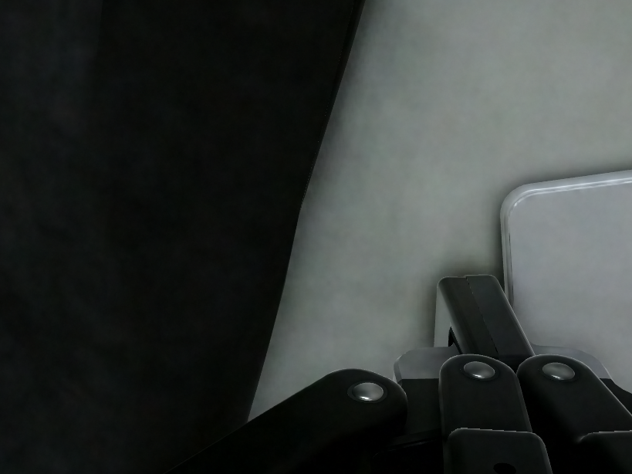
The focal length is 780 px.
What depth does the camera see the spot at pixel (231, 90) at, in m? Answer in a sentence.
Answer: The spot at pixel (231, 90) lies at roughly 0.114 m from the camera.
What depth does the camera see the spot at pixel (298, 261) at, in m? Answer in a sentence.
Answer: The spot at pixel (298, 261) lies at roughly 0.167 m from the camera.
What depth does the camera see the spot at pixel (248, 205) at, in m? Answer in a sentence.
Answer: The spot at pixel (248, 205) lies at roughly 0.124 m from the camera.
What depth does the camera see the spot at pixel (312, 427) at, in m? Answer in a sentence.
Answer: The spot at pixel (312, 427) lies at roughly 0.108 m from the camera.
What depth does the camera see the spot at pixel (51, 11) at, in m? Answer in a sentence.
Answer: The spot at pixel (51, 11) lies at roughly 0.102 m from the camera.
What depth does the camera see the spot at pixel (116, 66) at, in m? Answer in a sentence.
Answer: The spot at pixel (116, 66) lies at roughly 0.101 m from the camera.
